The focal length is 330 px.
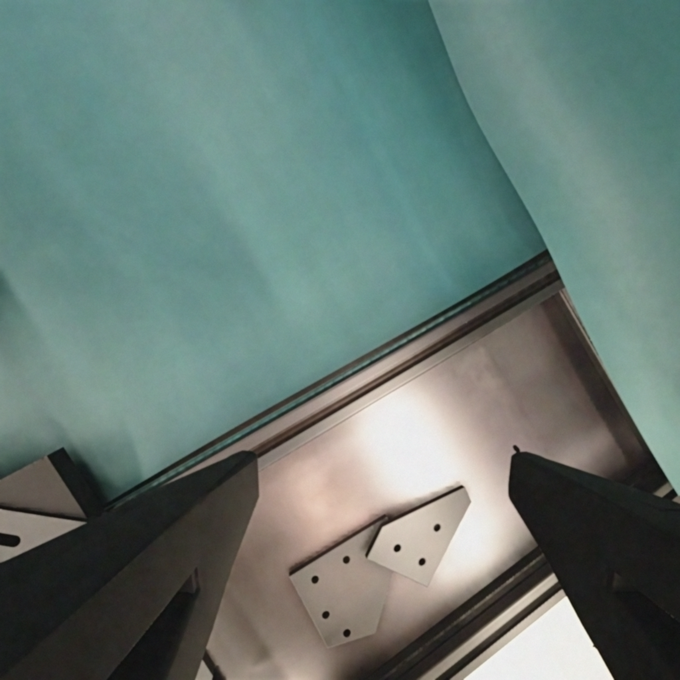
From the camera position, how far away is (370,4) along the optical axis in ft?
0.634

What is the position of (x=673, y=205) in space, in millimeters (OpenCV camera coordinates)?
(167, -67, 165)

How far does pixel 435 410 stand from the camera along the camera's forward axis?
208 mm

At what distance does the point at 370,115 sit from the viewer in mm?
194

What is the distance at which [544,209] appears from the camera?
0.195m

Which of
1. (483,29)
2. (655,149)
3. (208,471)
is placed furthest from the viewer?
(483,29)

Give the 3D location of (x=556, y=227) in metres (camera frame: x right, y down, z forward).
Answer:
(0.128, -0.066, 0.194)

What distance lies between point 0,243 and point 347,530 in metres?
0.237

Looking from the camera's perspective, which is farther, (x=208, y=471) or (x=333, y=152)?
(x=333, y=152)

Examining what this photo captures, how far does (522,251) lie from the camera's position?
0.681 feet

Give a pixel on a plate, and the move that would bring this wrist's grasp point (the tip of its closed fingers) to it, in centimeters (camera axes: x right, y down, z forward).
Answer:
(451,508), offset (6.0, 7.1, 13.4)

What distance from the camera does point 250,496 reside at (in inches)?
2.74

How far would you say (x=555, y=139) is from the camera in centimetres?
18.6

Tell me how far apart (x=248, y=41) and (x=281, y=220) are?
9.8cm

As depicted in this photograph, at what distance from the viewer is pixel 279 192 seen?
0.185 meters

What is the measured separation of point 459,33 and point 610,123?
0.333ft

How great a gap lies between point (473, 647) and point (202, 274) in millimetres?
264

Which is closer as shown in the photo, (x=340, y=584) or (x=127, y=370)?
(x=127, y=370)
